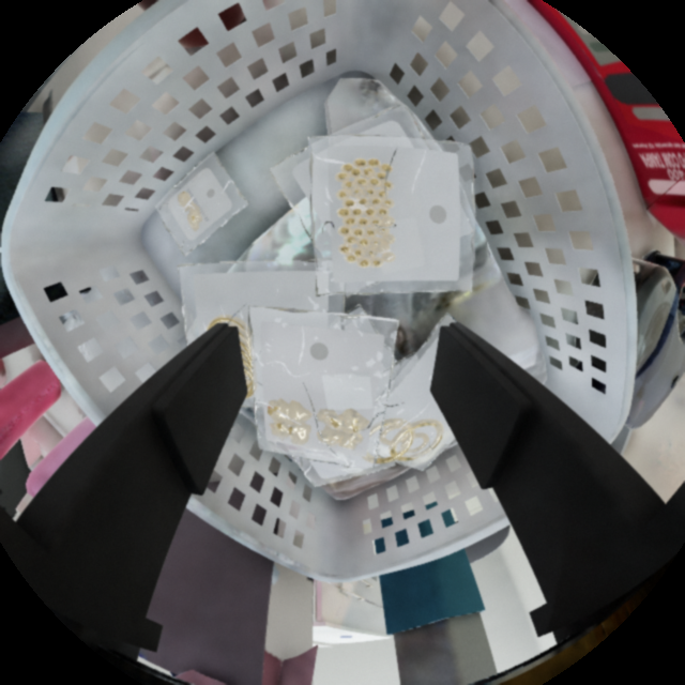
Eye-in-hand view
<question>Not the pixel distance, the real one: how far is the tiny earring card at pixel (197,200) from point (313,101)?
[A] 71 mm
[B] 118 mm</question>
<answer>A</answer>
<question>Which would the camera see as farther away: the tiny earring card at pixel (197,200) or the white basket at pixel (44,261)?
[A] the tiny earring card
[B] the white basket</question>
<answer>A</answer>
<question>I'd like to know which is nearer the camera: point (506,313) or point (105,400).
[A] point (105,400)
[B] point (506,313)</question>
<answer>A</answer>
<question>Relative to the camera, is point (626,351) farther off than point (313,101)?
[A] No
[B] Yes</question>
<answer>A</answer>
<question>Can you tell how far point (423,112) is from the camera?
[A] 51 mm
[B] 84 mm</question>
<answer>B</answer>
<question>How far is point (75,249) from where the picture was taken?
[A] 147 mm
[B] 300 mm
[C] 72 mm
[D] 611 mm</question>
<answer>C</answer>
<question>Checking: how far is point (626,351) from the white basket at pixel (44,261)?
[A] 48 mm
[B] 139 mm
[C] 236 mm
[D] 82 mm</question>
<answer>C</answer>
